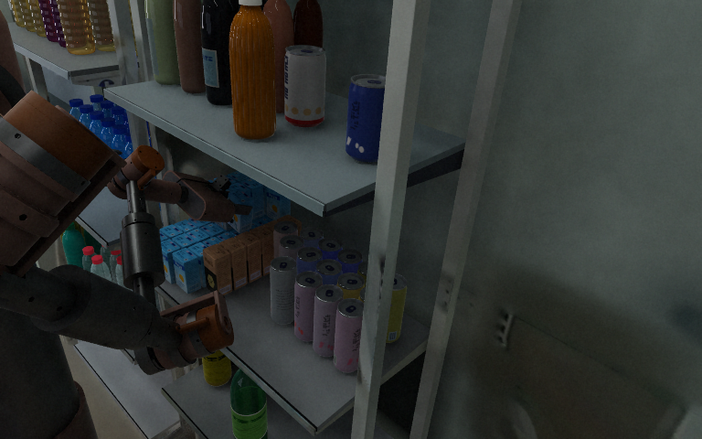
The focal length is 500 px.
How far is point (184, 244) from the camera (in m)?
1.124
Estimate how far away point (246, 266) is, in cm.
112.7
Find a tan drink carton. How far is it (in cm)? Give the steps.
Pixel: (239, 278)
Edge pixels: (229, 237), (244, 285)
Span in the image = sqrt((244 - 229)**2 + (285 - 237)**2) = 50 px
Physical span ~ 11.6 cm
Distance from the camera = focal length * physical span / span in the image = 500 * 11.6 / 50 = 116.0 cm
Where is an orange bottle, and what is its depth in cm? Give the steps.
Pixel: (260, 71)
Edge pixels: (251, 5), (254, 139)
Span in the image = sqrt((254 - 251)**2 + (139 - 5)**2) = 134 px
Physical span ~ 19.1 cm
Distance from the camera = focal length * physical span / span in the image = 500 * 19.1 / 134 = 71.3 cm
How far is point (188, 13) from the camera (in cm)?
88.4
